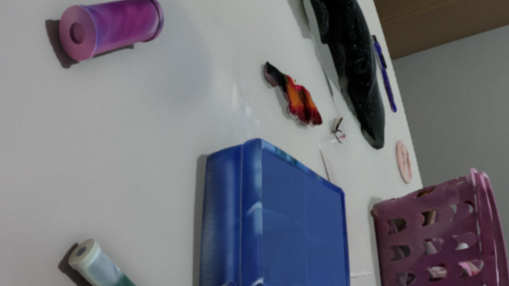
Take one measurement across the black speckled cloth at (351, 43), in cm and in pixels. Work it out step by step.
True size ~ 5.0 cm
Edge pixels: (330, 51), (371, 36)
Apparent size = sqrt((371 - 330)**2 + (51 - 36)**2) = 44 px
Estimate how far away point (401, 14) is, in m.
1.165
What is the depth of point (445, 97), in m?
1.594
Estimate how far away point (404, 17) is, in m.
1.171
